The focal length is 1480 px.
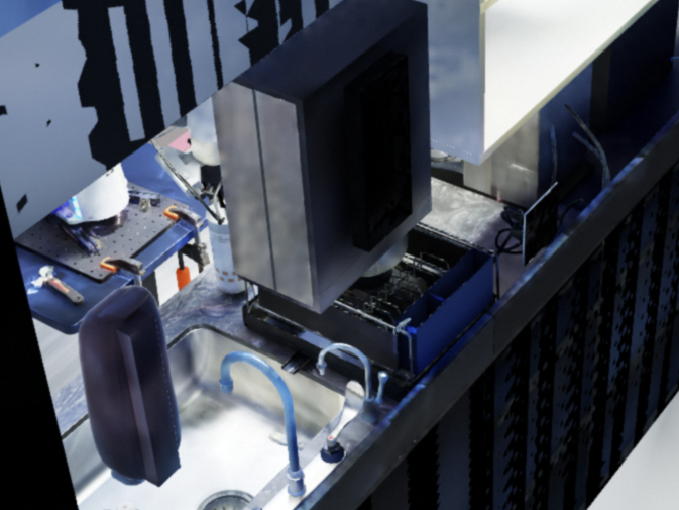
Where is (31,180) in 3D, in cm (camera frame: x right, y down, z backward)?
(-35.1, -8.5, -167.3)

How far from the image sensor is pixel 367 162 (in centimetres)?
221.8

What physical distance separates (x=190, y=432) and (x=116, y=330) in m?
1.06

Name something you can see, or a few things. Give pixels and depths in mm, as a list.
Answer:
- cutlery box (442, 302): 2651 mm

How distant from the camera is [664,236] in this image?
11.088 ft

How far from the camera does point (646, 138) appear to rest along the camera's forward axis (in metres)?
3.31

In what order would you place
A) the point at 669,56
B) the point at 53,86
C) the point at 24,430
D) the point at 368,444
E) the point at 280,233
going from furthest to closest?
the point at 669,56 > the point at 368,444 > the point at 280,233 > the point at 53,86 > the point at 24,430

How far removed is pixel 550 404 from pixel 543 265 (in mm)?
432

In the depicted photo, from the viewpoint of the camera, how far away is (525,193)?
10.144 feet

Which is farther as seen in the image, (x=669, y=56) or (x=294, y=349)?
(x=669, y=56)

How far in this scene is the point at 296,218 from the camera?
2160 millimetres

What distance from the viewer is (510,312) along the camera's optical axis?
109.25 inches

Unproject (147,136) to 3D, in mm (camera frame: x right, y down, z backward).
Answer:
(-224, -138, -1716)

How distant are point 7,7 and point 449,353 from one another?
1085mm

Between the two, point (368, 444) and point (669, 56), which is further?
point (669, 56)

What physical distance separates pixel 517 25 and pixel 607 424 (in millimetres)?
1163

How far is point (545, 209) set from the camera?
2762 millimetres

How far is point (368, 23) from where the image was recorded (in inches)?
85.23
